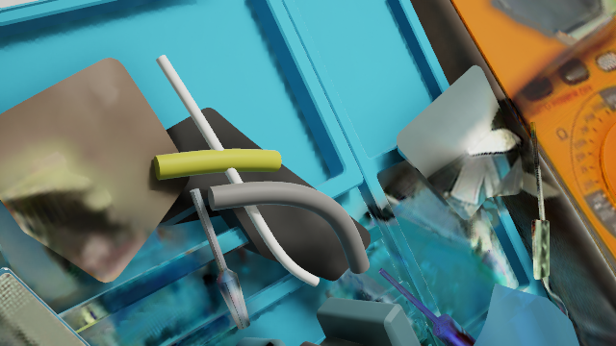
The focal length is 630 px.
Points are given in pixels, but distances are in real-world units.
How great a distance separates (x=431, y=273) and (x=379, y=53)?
7.3cm

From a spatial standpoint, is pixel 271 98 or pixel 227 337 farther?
pixel 271 98

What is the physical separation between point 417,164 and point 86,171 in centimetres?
9.8

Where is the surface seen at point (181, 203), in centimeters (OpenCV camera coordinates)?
(-2.9, 0.7, 14.4)

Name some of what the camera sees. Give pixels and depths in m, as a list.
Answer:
- thin stick (235, 293): 0.139 m
- purple screwdriver (452, 333): 0.178 m
- silver sheet (473, 139): 0.194 m
- brownish-grey flat square (105, 128): 0.125 m

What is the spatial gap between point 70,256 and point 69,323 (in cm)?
1.6

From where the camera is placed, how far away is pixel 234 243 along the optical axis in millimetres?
154

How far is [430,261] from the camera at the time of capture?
0.196 meters

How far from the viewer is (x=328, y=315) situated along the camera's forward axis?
141mm

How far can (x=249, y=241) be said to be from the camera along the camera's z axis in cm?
15.6

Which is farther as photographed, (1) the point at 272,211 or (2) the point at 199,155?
(1) the point at 272,211

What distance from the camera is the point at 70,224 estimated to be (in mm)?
124

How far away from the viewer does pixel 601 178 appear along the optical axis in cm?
20.5

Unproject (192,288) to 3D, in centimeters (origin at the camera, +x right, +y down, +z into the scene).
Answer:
(-2.8, 2.8, 15.4)

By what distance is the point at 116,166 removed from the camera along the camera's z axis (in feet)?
0.418

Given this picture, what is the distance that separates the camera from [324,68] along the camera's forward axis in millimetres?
185

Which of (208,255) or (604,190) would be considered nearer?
(208,255)
